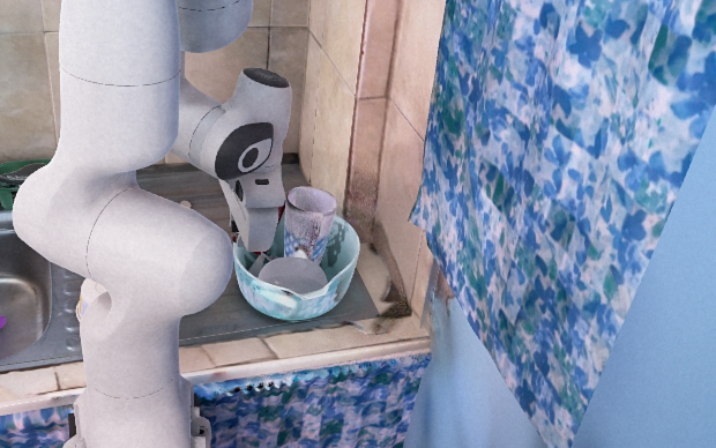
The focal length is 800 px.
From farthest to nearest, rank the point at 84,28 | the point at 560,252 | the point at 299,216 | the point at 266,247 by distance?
the point at 299,216 → the point at 266,247 → the point at 560,252 → the point at 84,28

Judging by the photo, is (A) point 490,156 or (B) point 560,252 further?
(A) point 490,156

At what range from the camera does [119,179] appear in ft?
2.730

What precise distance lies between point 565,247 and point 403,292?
56.5cm

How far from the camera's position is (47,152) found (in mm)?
1498

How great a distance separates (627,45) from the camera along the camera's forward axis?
2.272 feet

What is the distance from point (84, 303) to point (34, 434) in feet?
0.679

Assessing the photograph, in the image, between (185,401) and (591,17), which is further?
(185,401)

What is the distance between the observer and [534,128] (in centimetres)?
83.5

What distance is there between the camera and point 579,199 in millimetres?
778

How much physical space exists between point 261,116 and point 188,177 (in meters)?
0.525

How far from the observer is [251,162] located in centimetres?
110.7

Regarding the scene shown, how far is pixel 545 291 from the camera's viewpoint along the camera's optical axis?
84.8cm

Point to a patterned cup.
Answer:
[317, 215]

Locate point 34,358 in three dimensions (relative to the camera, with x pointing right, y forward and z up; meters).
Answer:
(-0.482, 1.184, -0.200)

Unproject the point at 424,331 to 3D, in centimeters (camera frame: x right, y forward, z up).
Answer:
(10.8, 129.7, -17.5)

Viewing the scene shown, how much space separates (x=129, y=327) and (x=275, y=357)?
0.400 meters

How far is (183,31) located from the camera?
0.910 m
